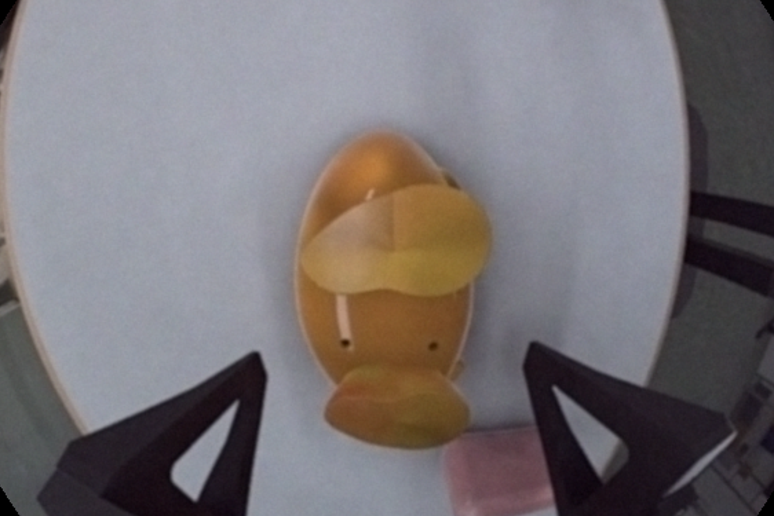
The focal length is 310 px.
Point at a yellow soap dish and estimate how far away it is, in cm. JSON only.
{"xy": [391, 231], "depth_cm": 7.6}
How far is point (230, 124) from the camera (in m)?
0.116
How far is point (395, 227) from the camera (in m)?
0.076
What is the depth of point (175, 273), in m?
0.131
